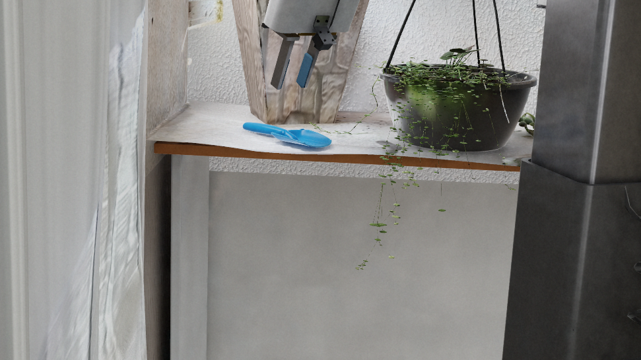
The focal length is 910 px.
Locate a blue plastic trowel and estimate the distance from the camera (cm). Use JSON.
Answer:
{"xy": [313, 142], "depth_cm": 146.0}

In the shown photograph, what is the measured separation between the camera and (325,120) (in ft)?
5.417

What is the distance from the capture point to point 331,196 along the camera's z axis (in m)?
1.859

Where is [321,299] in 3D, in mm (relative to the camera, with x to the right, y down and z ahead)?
(3, 252, 1912)

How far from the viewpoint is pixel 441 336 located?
6.330 feet

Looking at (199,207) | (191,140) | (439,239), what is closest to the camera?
(191,140)

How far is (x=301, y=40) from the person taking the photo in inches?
61.92

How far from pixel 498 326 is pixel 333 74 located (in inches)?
26.89

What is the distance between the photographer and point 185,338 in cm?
165.2

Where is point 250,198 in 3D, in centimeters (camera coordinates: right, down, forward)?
(-14.3, 3.8, 186.1)

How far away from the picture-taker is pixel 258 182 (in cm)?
185.3

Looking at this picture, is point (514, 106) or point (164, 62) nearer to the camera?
point (514, 106)

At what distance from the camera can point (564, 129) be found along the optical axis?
1016mm

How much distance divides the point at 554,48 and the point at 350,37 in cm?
61.9

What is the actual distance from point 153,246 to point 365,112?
1.685ft

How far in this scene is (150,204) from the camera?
148.6cm

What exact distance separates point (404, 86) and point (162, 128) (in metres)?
0.402

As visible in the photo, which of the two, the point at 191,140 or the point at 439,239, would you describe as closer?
the point at 191,140

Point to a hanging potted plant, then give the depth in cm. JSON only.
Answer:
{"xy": [419, 111], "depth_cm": 143.5}
